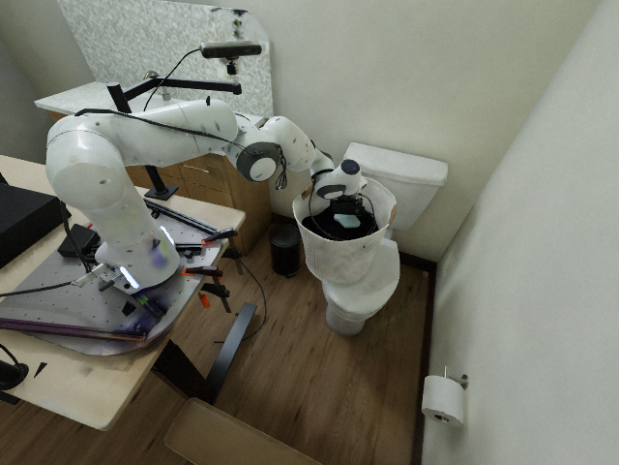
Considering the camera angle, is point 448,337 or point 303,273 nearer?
point 448,337

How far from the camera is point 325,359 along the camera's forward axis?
1.400m

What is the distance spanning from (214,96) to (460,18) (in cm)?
122.9

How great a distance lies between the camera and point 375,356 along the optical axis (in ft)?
4.673

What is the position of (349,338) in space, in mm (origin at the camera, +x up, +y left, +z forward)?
(-592, -225, 1484)

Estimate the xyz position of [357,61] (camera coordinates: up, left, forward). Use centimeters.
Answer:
(74.1, -20.8, 115.1)

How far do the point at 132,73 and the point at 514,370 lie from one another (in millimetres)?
2297

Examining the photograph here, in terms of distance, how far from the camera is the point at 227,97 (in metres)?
1.492

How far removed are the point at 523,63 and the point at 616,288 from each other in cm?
88.8

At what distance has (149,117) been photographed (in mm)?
510

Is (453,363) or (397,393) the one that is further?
(397,393)

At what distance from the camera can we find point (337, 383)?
1.325 m

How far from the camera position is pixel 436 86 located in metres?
1.105

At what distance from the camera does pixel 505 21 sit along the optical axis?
90.8 cm

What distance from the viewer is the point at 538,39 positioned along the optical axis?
90.7 cm

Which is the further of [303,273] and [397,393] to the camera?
[303,273]

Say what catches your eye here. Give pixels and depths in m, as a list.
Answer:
- white toilet tank (401, 166): 1.254 m
- toilet paper roll (440, 389): 0.844 m
- black pedal bin (283, 257): 1.625 m

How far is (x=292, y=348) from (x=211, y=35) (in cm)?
163.9
